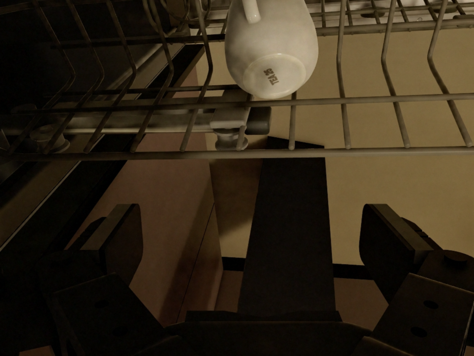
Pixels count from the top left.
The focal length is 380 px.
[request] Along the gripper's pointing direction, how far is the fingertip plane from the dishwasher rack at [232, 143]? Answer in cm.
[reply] About 14.0 cm.
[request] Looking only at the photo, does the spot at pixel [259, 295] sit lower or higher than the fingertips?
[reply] Lower.
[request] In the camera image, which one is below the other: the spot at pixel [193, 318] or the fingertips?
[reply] The spot at pixel [193, 318].
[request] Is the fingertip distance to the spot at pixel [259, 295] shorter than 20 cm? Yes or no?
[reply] No.
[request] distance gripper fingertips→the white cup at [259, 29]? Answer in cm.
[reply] About 15.0 cm.
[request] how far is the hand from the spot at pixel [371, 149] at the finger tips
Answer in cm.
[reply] About 13.6 cm.
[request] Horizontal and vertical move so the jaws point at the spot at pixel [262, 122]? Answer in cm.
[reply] 1.4 cm right, 1.3 cm up.
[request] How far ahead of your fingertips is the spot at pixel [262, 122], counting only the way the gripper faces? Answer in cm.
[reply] About 15.4 cm.
